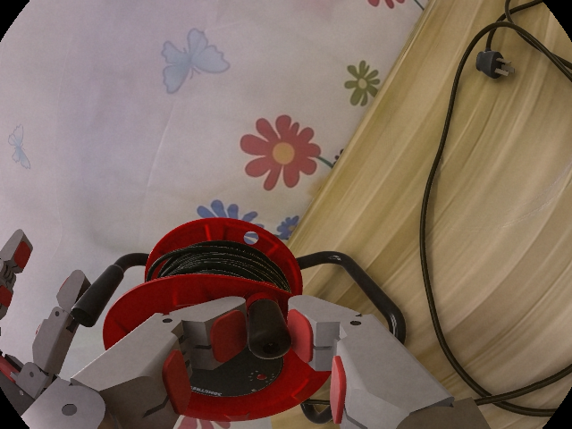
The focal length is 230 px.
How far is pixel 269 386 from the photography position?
0.21m

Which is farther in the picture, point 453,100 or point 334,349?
point 453,100

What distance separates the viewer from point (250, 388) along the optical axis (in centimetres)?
20.7

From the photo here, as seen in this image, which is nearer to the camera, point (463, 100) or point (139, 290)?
point (139, 290)

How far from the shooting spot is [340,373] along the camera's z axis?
6.9 cm

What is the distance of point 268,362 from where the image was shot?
19.8 centimetres

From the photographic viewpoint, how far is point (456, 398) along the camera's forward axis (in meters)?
0.12

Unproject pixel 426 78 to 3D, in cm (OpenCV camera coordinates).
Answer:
(22.0, -21.3, 26.9)

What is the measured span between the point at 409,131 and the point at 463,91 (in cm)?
10.4

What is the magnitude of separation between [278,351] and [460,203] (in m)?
0.22

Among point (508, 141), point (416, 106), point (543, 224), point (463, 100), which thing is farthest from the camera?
point (416, 106)

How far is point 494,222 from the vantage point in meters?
0.15

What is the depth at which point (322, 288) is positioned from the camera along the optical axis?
1.242 ft

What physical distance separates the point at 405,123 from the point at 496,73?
0.17 metres

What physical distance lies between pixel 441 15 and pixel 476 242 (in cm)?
41.0

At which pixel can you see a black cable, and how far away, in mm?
(490,63), 142 mm

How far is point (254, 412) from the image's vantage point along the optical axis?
0.21m

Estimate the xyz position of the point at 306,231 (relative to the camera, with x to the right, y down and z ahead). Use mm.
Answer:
(44, 38, 498)
